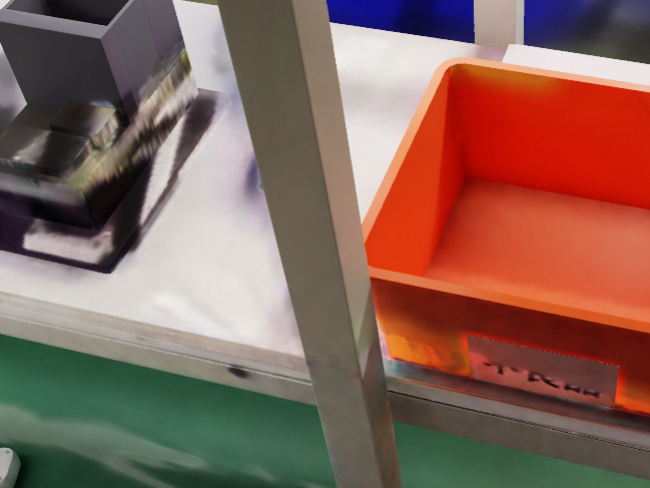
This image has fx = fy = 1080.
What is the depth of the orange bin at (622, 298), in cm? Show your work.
Actual span: about 24.6 cm
Opposite edges: (557, 395), (607, 79)
Span in pixels = sqrt((607 - 557)^2 + (395 - 79)^2) = 320 px
Depth = focal length * actual span / span in pixels = 1080 * 24.6 / 320 = 83.0 cm
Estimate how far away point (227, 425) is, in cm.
142.0
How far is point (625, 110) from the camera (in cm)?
83.0
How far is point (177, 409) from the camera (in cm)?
144.0
